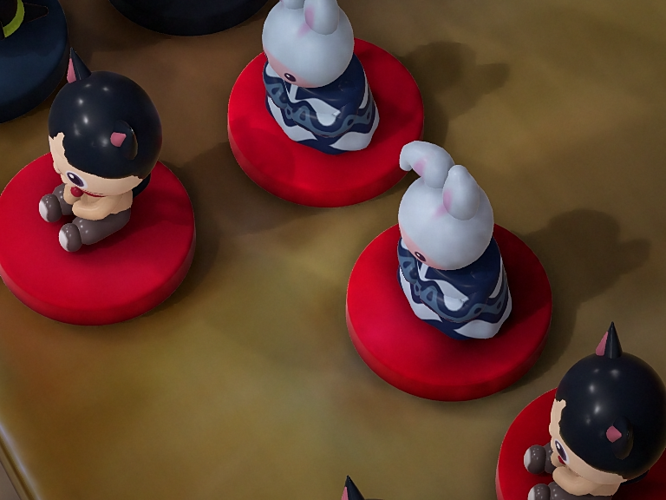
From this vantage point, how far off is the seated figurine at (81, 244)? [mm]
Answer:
Roughly 578 mm
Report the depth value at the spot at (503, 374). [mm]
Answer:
Roughly 566 mm
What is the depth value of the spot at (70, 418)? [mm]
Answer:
Roughly 566 mm
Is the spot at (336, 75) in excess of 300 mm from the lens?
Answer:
Yes
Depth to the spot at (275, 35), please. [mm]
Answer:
Roughly 576 mm
